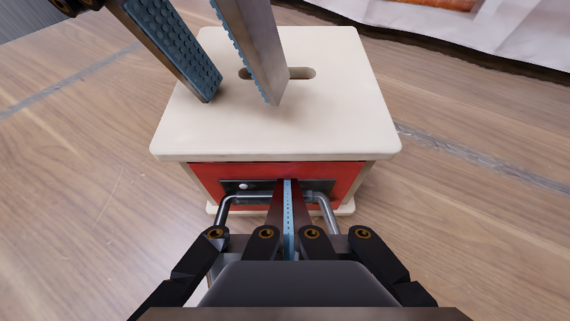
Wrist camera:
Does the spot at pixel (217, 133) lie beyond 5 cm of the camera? yes
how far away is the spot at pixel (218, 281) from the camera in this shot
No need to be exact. roughly 3 cm
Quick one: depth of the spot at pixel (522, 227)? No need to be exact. roughly 21 cm
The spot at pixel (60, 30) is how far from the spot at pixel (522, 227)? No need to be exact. roughly 80 cm
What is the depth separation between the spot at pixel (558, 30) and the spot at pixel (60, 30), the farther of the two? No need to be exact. roughly 14 cm
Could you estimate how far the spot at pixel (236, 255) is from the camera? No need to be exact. roughly 8 cm
